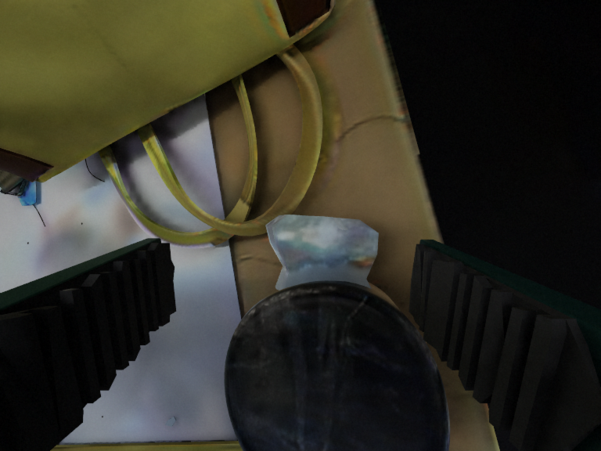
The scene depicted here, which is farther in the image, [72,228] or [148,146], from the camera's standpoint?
[72,228]

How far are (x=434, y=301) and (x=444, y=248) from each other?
0.58 inches

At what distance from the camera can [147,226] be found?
7.79 inches

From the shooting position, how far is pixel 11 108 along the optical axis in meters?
0.14

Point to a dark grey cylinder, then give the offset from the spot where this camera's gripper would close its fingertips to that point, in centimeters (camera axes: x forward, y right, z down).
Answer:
[310, 335], offset (3.5, 0.7, 3.4)

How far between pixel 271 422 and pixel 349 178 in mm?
150

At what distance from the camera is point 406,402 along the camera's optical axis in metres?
0.10

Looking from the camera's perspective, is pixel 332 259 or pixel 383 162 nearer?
pixel 332 259

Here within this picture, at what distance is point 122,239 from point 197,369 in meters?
0.14

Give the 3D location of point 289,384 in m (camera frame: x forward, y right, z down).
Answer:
(0.112, -0.005, 0.074)

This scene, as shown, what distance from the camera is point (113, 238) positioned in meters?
0.23

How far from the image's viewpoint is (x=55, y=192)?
256 millimetres

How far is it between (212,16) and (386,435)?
0.795 ft

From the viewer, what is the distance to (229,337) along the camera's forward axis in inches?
7.41

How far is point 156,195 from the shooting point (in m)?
0.22

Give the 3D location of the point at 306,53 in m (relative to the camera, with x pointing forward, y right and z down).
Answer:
(0.193, 0.005, -0.137)

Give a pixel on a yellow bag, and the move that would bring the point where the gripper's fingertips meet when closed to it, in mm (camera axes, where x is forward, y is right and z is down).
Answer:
(59, 80), offset (67, -140, -102)

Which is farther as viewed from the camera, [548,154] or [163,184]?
[548,154]

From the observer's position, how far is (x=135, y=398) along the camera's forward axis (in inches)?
8.20
